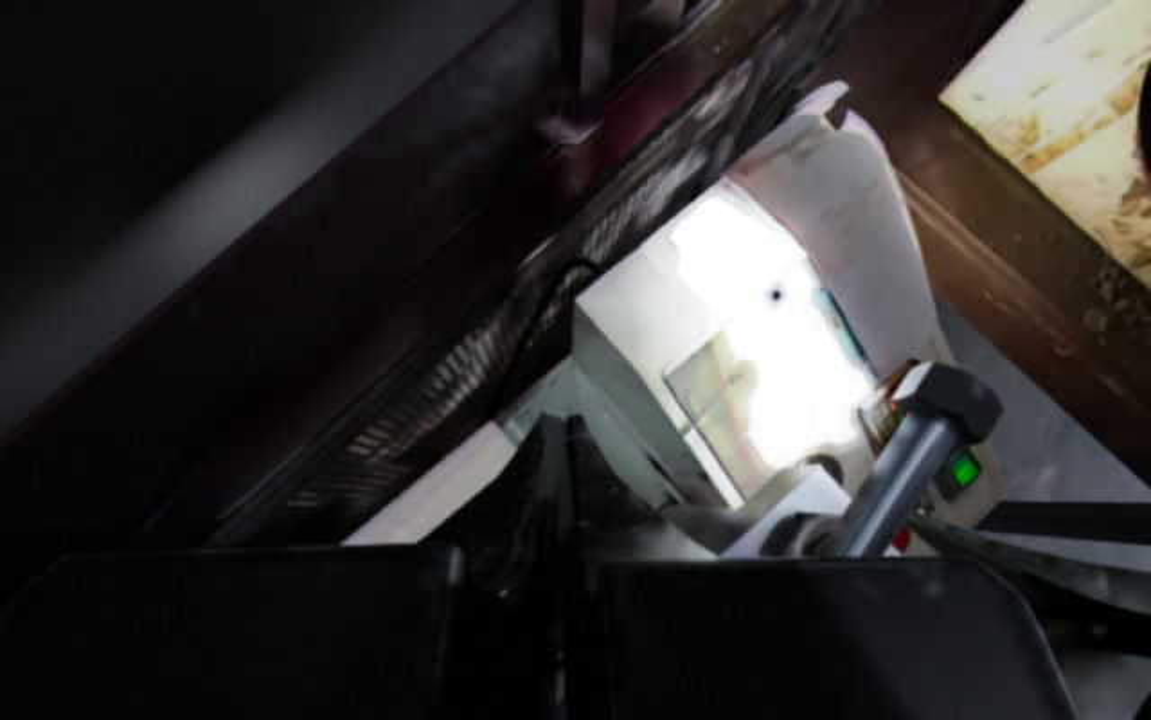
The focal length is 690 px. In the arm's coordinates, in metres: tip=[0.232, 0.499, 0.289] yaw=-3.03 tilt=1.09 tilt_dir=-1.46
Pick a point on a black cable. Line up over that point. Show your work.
Black cable: at (565, 269)
Where the gripper would land: (561, 472)
Gap right in the picture: about 0.004 m
Gap up in the picture: about 0.151 m
Picture right, in the arm's axes = (cos(yaw), sin(yaw)) = (cos(-3.03), sin(-3.03)) = (-0.994, -0.111)
Picture up, in the arm's axes = (-sin(yaw), cos(yaw)) = (0.111, -0.994)
Move = gap right * picture right + gap up * picture up = 0.004 * (-0.994, -0.111) + 0.151 * (0.111, -0.994) = (0.013, -0.151) m
New position = tip + move = (0.232, 0.499) + (0.013, -0.151) = (0.245, 0.348) m
Distance to move = sqrt(0.013^2 + (-0.151)^2) = 0.152 m
Lined up to begin with (within 0.02 m)? 0.152 >= 0.02, so no
